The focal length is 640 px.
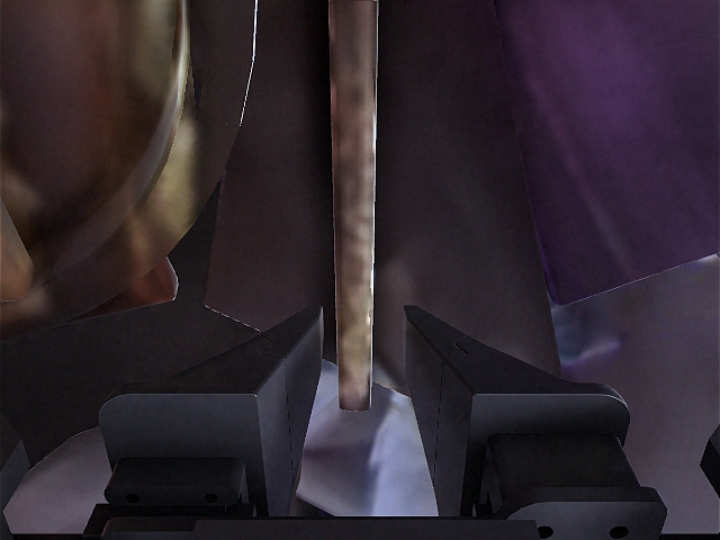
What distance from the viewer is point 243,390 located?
0.11 meters

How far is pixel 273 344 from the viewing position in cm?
14.3

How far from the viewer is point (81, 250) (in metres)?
0.16

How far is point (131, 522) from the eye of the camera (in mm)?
104

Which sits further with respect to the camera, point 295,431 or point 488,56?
point 488,56

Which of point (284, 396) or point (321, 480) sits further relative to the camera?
point (321, 480)

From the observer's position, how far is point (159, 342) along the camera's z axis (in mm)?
448

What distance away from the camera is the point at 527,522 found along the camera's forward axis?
91mm

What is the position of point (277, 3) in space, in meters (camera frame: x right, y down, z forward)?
(-0.024, -0.078, 0.190)

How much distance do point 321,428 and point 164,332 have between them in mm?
141

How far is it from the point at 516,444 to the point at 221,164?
3.34 inches

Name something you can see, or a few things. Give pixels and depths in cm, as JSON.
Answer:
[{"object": "long thin stick", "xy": [354, 296], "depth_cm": 24.1}]

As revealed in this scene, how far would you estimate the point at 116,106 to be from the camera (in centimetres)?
15.1

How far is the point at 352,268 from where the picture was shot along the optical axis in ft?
0.77

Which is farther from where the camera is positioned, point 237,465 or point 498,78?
point 498,78

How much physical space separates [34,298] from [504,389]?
0.12 m

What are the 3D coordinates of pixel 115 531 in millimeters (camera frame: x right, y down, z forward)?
(-39, 42, 103)
